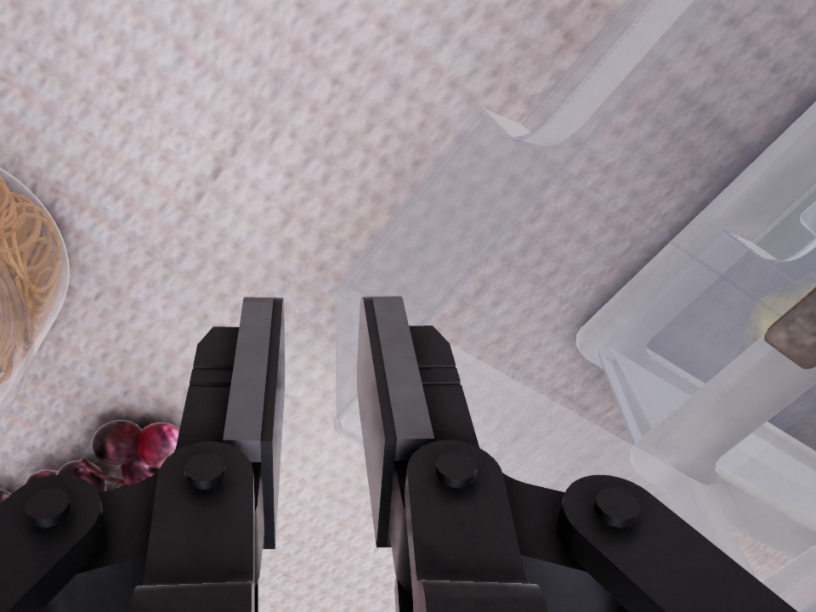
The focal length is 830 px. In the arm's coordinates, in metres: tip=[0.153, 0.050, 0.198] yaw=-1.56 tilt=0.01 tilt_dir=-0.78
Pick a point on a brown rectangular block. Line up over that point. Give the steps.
Brown rectangular block: at (801, 325)
Going straight down, the gripper lands at: (309, 76)
Offset right in the picture ~ 0.132 m
Offset up in the picture ~ -0.042 m
Picture right, in the arm's axes = (cos(yaw), sin(yaw)) = (cos(-1.56), sin(-1.56)) = (0.011, -1.000)
Picture up, in the arm's axes = (-sin(yaw), cos(yaw)) = (1.000, 0.011)
Move = offset right * picture right + offset up * picture up = 0.132 * (0.011, -1.000) + (-0.042) * (1.000, 0.011) = (-0.041, -0.132) m
Goal = tip + move = (0.153, 0.050) + (-0.041, -0.132) = (0.112, -0.082) m
Distance to move = sqrt((-0.041)**2 + (-0.132)**2) = 0.138 m
Lined up before moving (within 0.02 m)? 0.138 >= 0.02, so no
